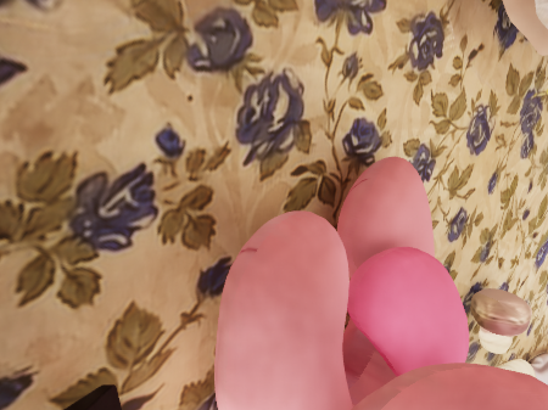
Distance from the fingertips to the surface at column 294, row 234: 4 centimeters.
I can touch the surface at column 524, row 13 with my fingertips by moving 9 centimeters to the right, 8 centimeters up and 13 centimeters forward.
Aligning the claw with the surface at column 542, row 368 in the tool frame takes 23 centimeters to the right and 22 centimeters down.
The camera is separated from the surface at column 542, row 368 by 44 centimeters.
